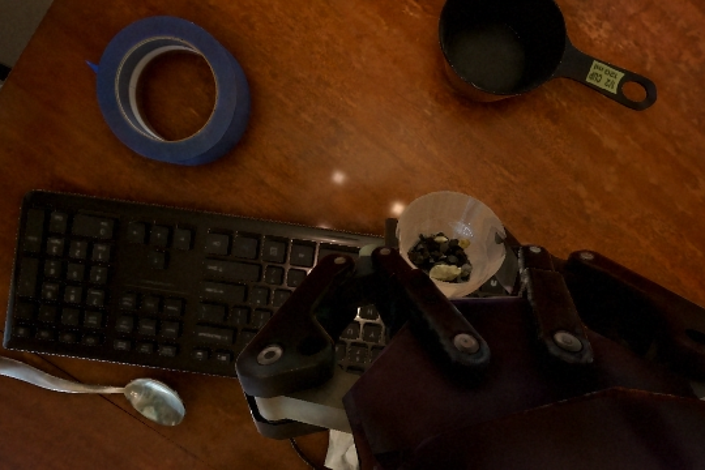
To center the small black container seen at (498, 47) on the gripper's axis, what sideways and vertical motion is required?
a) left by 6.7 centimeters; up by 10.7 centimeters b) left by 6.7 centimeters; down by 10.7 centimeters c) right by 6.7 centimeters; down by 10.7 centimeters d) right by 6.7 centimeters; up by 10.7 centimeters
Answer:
d
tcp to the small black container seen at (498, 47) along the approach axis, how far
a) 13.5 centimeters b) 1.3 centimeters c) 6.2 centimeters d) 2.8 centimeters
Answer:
a
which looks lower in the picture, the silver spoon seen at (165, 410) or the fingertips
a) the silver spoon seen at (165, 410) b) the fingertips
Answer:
a
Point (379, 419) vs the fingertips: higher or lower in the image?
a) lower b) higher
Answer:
a
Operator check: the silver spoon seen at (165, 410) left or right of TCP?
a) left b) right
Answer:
a
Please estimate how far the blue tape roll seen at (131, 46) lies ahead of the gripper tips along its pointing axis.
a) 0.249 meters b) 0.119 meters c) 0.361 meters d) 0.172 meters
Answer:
b
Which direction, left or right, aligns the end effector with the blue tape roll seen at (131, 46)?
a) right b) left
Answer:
b
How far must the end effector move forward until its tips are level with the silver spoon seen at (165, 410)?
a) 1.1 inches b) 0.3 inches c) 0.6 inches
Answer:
a
